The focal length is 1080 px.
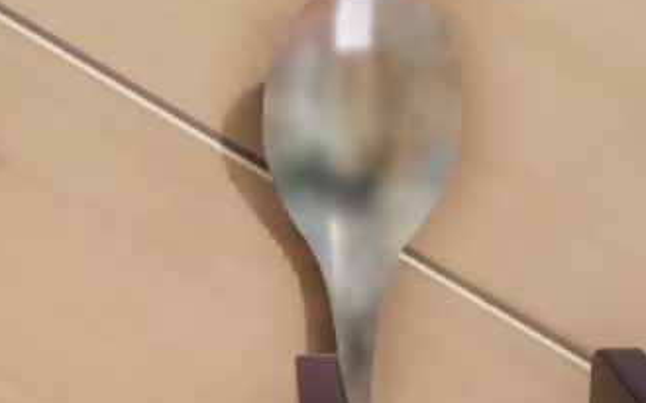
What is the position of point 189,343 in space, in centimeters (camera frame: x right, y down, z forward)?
(-2.5, 2.7, 20.2)

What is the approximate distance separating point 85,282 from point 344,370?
5.1cm

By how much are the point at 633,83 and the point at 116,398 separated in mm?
112

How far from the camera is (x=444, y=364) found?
20.7cm

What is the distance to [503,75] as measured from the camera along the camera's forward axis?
192 millimetres

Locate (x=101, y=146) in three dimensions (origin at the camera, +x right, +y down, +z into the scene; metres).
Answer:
(-0.040, -0.010, 0.191)

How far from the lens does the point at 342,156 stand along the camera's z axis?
0.192 m

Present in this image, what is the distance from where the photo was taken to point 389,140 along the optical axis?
19.0 centimetres

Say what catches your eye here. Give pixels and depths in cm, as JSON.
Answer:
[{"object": "silver spoon", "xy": [393, 148], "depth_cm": 19.0}]

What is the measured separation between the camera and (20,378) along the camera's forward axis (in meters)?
0.202

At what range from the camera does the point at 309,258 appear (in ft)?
0.653

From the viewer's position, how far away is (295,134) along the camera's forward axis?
18.6 centimetres

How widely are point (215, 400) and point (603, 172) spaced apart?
8.4 cm

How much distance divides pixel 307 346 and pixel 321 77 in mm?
54

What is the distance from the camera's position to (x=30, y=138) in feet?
0.621
